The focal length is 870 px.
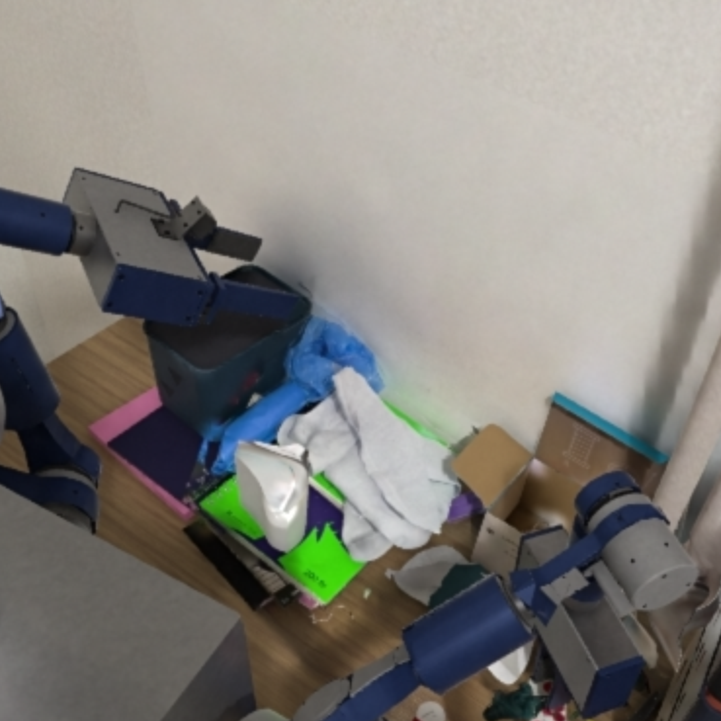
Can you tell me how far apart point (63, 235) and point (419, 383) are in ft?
1.711

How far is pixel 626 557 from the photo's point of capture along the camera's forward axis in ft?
1.991

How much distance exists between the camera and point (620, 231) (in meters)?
0.796

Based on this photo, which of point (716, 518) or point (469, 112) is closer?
point (716, 518)

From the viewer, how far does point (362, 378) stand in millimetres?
1067

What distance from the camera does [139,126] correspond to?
1232 mm

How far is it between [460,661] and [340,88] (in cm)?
60.1

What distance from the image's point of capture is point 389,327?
3.589ft

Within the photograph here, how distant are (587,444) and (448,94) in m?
0.398

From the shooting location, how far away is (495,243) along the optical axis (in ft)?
2.970

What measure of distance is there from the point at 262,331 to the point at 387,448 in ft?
0.719

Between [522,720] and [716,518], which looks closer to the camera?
[716,518]

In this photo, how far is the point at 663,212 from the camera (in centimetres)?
75.7

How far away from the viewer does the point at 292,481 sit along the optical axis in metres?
0.938

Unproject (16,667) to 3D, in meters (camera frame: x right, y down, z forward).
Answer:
(-0.171, 0.154, 0.429)

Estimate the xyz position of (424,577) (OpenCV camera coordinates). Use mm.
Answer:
(76, 254, 990)

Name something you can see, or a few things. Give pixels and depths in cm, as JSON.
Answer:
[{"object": "glossy white packaging", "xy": [260, 464], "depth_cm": 95.1}, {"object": "green spiral notebook", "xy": [315, 575], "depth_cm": 96.9}, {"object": "dark crate", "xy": [262, 362], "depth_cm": 110.3}]
